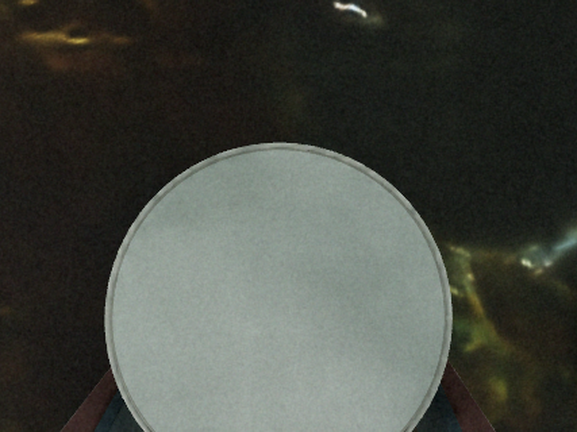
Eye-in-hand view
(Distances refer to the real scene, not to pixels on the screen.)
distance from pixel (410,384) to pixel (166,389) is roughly 2 in
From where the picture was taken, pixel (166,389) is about 5 in away.
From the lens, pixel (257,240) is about 5 in away.
